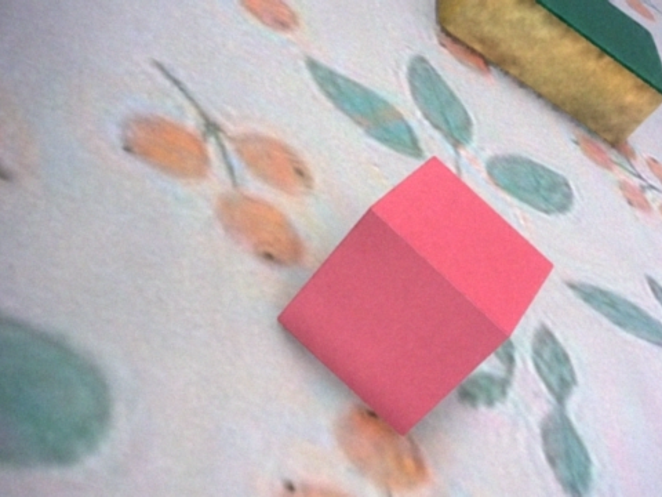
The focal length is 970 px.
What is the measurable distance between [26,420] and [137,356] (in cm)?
2.6

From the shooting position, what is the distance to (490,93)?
0.35m

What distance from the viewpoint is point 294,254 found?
21.6 cm

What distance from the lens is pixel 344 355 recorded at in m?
0.19

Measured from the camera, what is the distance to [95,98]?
0.701 feet

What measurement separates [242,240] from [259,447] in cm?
5.4

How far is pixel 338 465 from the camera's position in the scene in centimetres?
17.6

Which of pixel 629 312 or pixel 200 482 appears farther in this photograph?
pixel 629 312

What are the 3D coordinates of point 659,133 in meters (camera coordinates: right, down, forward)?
(0.147, -0.052, 0.430)

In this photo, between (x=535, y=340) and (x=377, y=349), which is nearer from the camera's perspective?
(x=377, y=349)

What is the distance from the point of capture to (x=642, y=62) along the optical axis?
0.37 meters

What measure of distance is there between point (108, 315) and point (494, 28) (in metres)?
0.23

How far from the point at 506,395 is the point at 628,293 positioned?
93mm

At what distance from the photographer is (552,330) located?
0.26 m

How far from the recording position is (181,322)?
179 millimetres

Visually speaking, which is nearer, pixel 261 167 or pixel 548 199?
pixel 261 167

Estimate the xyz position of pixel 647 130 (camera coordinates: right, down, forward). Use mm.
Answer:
(139, -52, 423)
